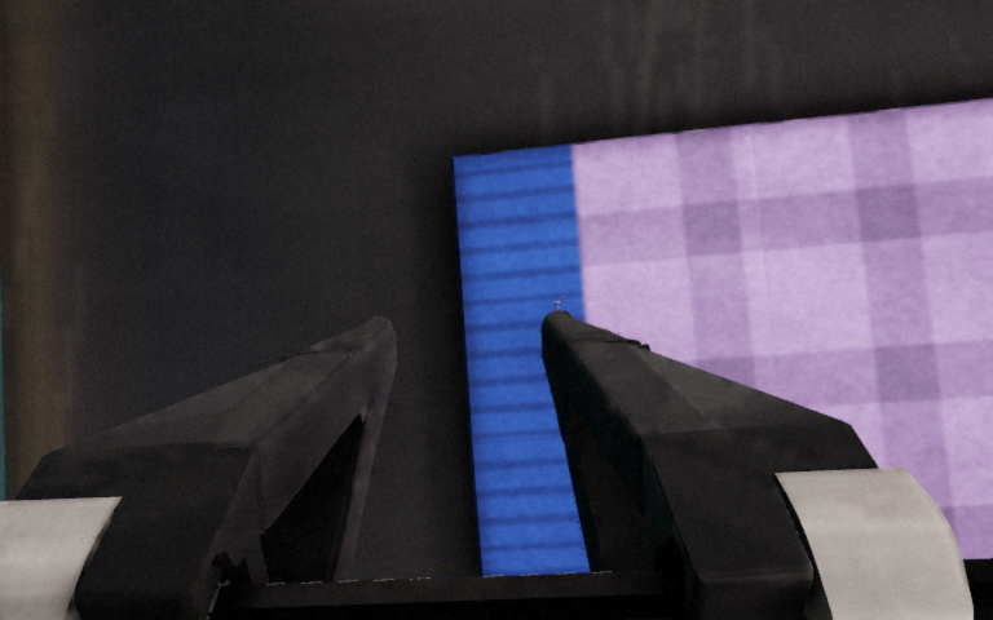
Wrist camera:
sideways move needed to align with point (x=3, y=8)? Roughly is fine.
left by 14 centimeters

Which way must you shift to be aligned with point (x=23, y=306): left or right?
left

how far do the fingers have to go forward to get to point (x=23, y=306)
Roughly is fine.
roughly 6 centimeters

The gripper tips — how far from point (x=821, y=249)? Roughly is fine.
roughly 10 centimeters

